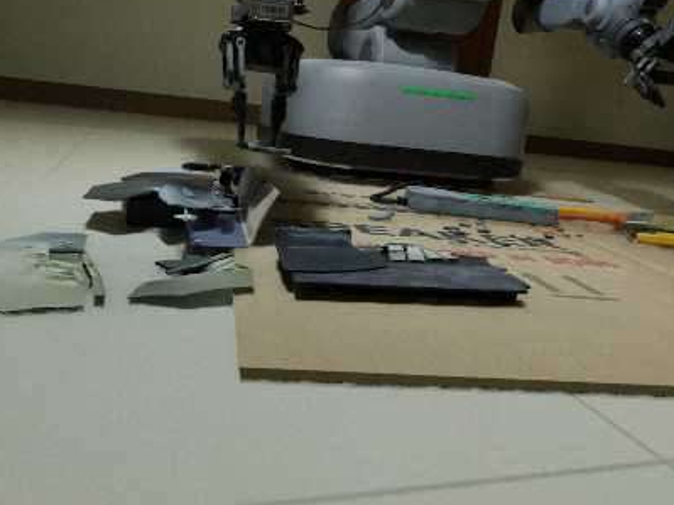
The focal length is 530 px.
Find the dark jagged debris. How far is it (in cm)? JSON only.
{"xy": [358, 269], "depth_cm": 44.2}
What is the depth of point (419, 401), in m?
0.30
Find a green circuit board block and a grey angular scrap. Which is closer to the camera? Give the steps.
Green circuit board block: pixel (527, 211), depth: about 82.1 cm
Grey angular scrap: pixel (220, 276), depth: about 41.8 cm
Depths: 41.8 < 82.1
Answer: grey angular scrap
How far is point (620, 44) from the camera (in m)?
0.90
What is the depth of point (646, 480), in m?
0.25
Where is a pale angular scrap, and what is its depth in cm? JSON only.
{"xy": [0, 276], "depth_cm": 39.1}
